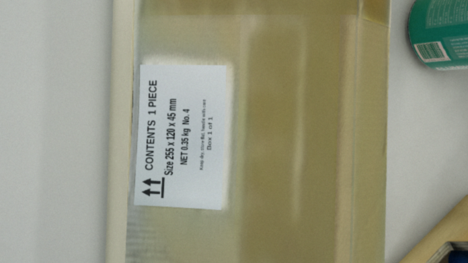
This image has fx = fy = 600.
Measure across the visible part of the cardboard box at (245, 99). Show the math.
Physical span ≈ 15.7 cm
Edges: (110, 96), (387, 103)
Span in pixels = √((387 − 110)² + (103 − 96)²) = 277 px
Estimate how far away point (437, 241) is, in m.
0.467
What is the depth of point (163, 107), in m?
0.320
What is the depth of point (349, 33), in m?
0.302
